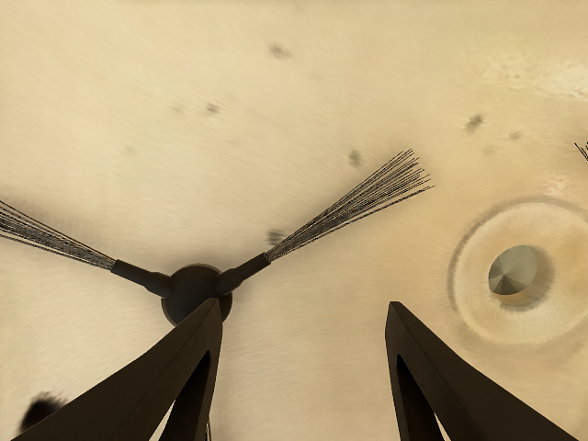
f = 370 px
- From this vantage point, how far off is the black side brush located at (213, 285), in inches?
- 5.1 inches
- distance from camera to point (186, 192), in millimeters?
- 137 millimeters
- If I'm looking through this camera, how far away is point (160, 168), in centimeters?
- 13.4 centimeters
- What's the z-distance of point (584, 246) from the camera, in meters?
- 0.148 meters
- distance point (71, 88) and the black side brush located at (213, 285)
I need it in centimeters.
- 8.1 centimeters
